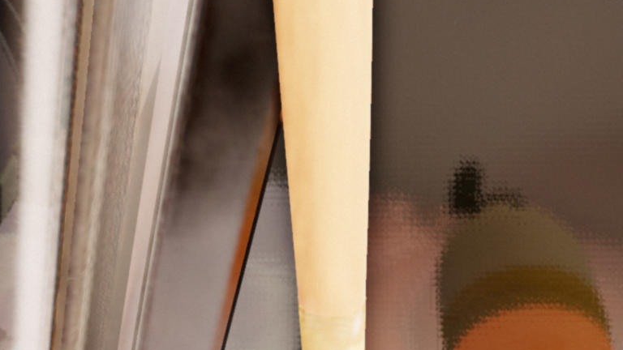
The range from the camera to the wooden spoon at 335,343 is 19.4 centimetres.
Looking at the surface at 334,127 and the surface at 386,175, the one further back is the surface at 386,175.
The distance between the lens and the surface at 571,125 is 17.8 centimetres.
